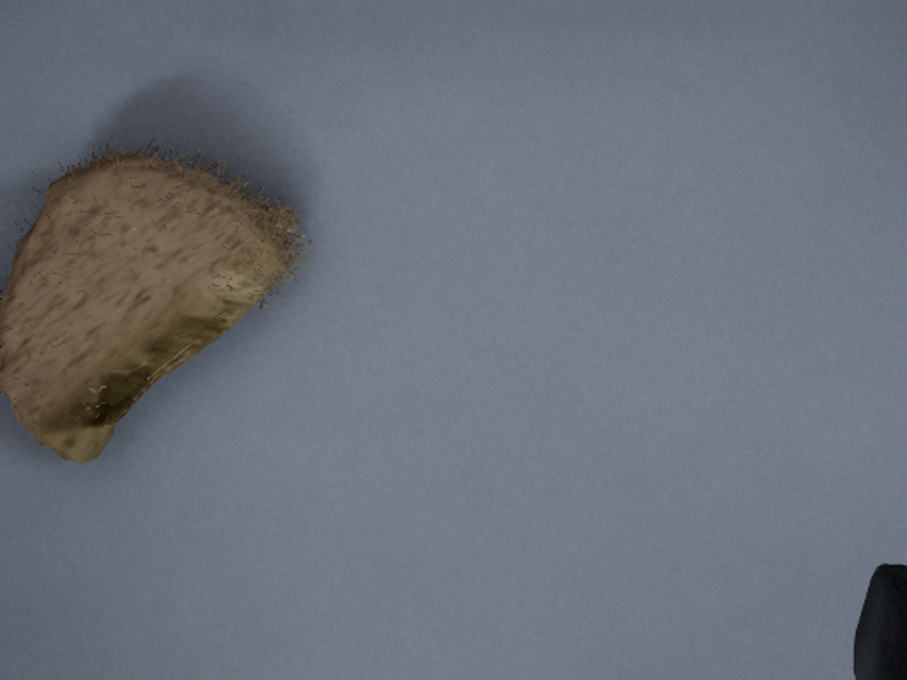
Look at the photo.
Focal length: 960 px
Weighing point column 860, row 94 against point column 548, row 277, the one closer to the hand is point column 548, row 277.
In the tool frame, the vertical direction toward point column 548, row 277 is down.
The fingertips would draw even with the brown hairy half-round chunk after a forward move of 16 cm.
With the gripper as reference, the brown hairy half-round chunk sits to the left.
